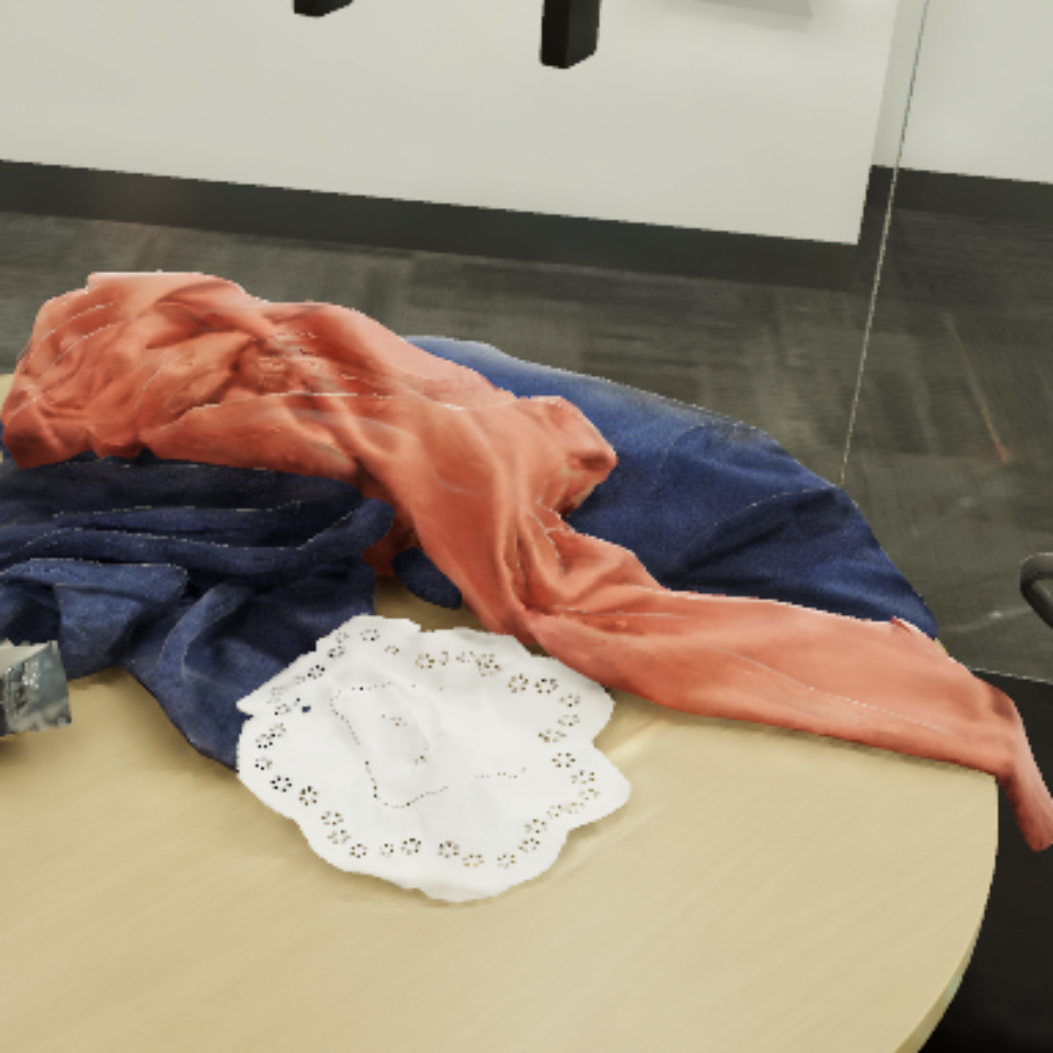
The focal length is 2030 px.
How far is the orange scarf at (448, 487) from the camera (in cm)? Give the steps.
Physical span ≈ 72.7 cm
Endpoints: (33, 331), (1014, 701)
Span in pixels = √((1014 − 33)² + (701 − 331)²) = 1048 px
Depth = focal length × physical span ÷ span in pixels = 2030 × 72.7 ÷ 1048 = 140.8 cm
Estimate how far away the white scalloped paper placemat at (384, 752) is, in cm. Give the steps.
Physical span ≈ 22.8 cm
Endpoints: (242, 730), (629, 791)
Span in pixels = √((629 − 242)² + (791 − 730)²) = 392 px
Depth = focal length × physical span ÷ span in pixels = 2030 × 22.8 ÷ 392 = 118.1 cm
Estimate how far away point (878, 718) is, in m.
1.28
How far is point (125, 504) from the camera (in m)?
1.35
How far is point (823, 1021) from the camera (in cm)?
105.2
